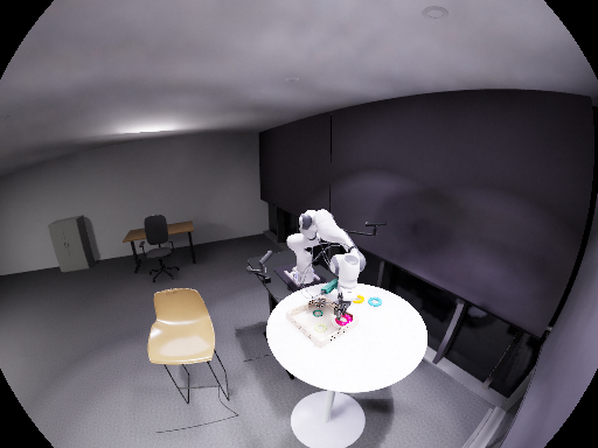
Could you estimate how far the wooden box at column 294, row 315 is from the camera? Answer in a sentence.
Its depth is about 124.0 centimetres.
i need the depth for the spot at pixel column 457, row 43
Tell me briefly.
Close to 66.2 centimetres.
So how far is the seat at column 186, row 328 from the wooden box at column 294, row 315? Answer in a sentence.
It's about 96.1 centimetres.
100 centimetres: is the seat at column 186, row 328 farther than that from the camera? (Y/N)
Y
